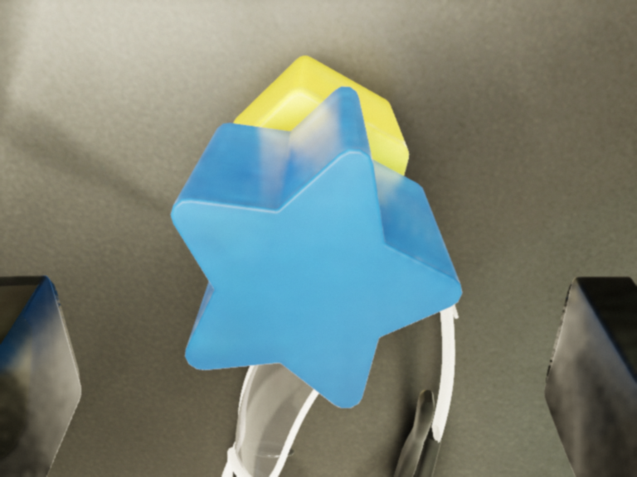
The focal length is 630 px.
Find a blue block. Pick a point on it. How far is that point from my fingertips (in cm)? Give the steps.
Where the fingertips would meet: at (312, 301), depth ≈ 9.0 cm
Blue block: at (291, 206), depth ≈ 8.6 cm
Forward = object depth - fingertip depth = 8.6 - 9.0 = -0.4 cm
Right of the fingertips ≈ -0.3 cm
Down from the fingertips ≈ -1.3 cm
Straight-line distance = √(forward² + right² + down²) = √((-0.4)² + (-0.3)² + (-1.3)²) = 1.4 cm
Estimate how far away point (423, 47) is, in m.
0.154
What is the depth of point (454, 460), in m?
0.211
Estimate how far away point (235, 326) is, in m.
0.094
